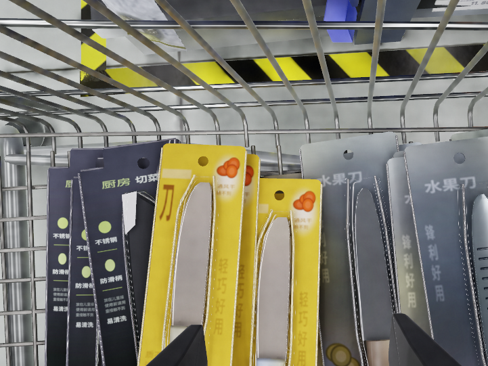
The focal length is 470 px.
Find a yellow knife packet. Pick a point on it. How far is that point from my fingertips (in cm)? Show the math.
Where the fingertips would meet: pixel (297, 339), depth ≈ 11.2 cm
Yellow knife packet: pixel (292, 223), depth ≈ 35.0 cm
Forward = object depth - fingertip depth = 35.0 - 11.2 = 23.8 cm
Right of the fingertips ≈ -0.2 cm
Down from the fingertips ≈ -0.7 cm
Total distance = √(forward² + right² + down²) = √(23.8² + (-0.2)² + (-0.7)²) = 23.8 cm
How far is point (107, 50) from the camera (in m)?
0.242
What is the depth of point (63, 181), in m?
0.382
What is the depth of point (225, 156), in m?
0.353
